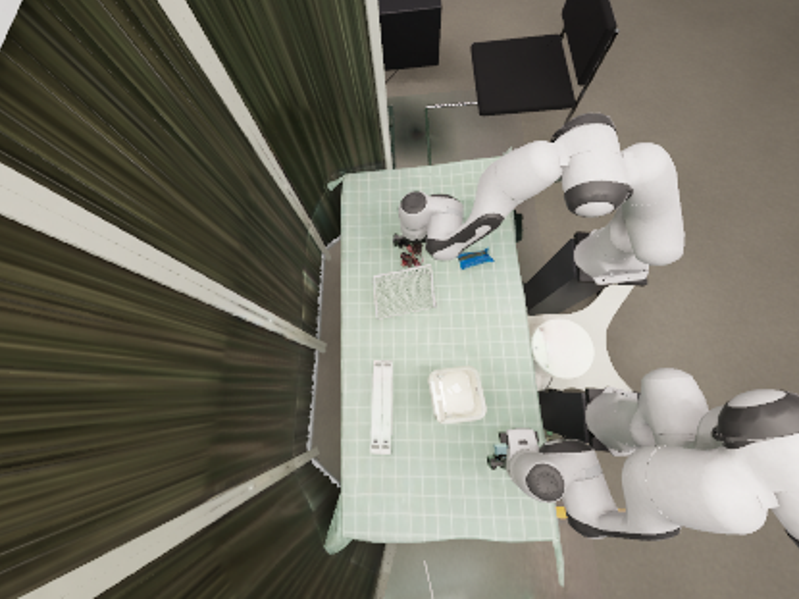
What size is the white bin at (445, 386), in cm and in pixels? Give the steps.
True size ≈ 15.7 cm
Edge pixels: (452, 368), (461, 421)
Size in the image = sqrt((461 - 452)^2 + (421 - 368)^2) = 54 px
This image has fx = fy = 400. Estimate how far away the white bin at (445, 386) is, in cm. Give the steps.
Depth = focal length * true size / size in the image = 400 * 15.7 / 54 = 116.3 cm
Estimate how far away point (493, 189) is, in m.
0.878
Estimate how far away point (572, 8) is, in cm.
170.0
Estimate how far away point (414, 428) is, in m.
1.217
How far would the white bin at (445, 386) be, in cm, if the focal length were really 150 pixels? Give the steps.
Depth = focal length * true size / size in the image = 150 * 15.7 / 54 = 43.6 cm
